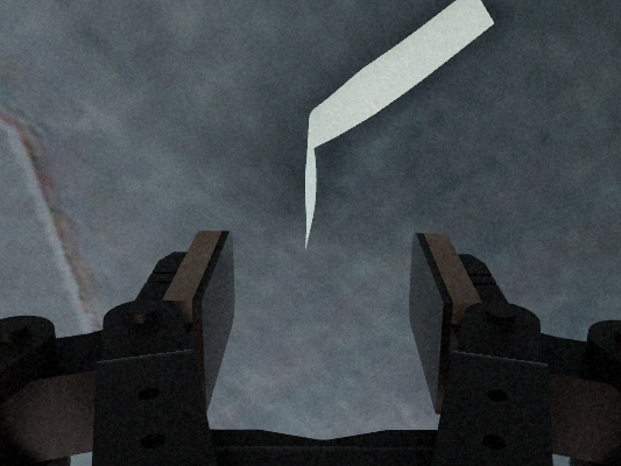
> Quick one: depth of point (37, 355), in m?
Approximately 0.10 m.
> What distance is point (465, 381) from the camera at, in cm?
Approximately 9 cm.
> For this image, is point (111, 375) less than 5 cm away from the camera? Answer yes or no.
No.
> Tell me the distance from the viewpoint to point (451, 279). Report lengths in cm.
Approximately 13 cm.
